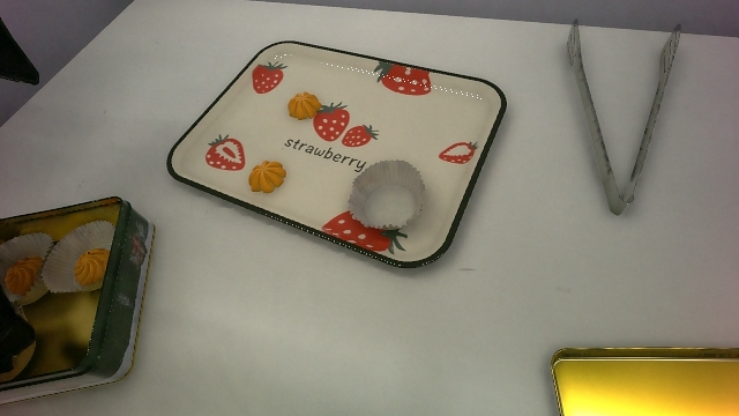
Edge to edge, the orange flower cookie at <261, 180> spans 4.1 cm.
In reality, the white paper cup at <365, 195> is 7.3 cm wide.
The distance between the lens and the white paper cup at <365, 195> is 41.0 cm.
